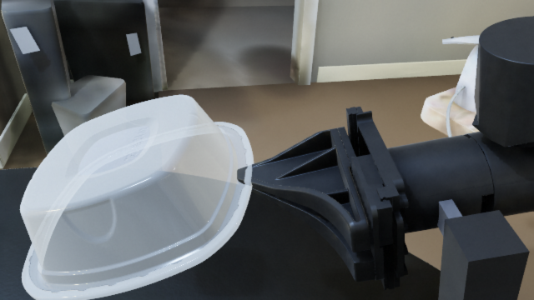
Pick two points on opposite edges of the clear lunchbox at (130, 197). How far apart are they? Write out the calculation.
Real span ~ 16.2 cm
Edges: (27, 232), (253, 157)
Span in the image = sqrt((253 - 27)**2 + (232 - 157)**2) = 238 px
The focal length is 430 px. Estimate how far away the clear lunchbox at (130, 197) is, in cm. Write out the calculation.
Distance = focal length * real span / span in the image = 430 * 16.2 / 238 = 29.3 cm
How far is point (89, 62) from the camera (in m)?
2.071
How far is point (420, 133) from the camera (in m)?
2.080
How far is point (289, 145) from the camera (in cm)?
194.1
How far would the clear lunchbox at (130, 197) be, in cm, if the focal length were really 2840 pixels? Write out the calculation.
Distance = focal length * real span / span in the image = 2840 * 16.2 / 238 = 193.3 cm
